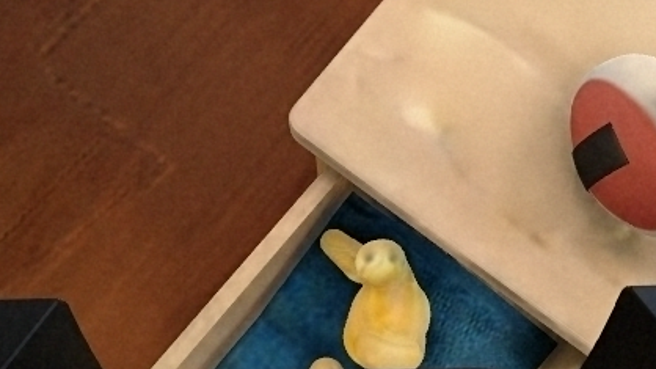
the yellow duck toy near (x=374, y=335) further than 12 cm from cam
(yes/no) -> yes
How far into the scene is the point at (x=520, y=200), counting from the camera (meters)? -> about 0.169 m
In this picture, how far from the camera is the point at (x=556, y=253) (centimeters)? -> about 16.4 cm
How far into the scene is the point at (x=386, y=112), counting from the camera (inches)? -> about 7.0 in
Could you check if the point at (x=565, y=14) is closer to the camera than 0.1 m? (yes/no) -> no
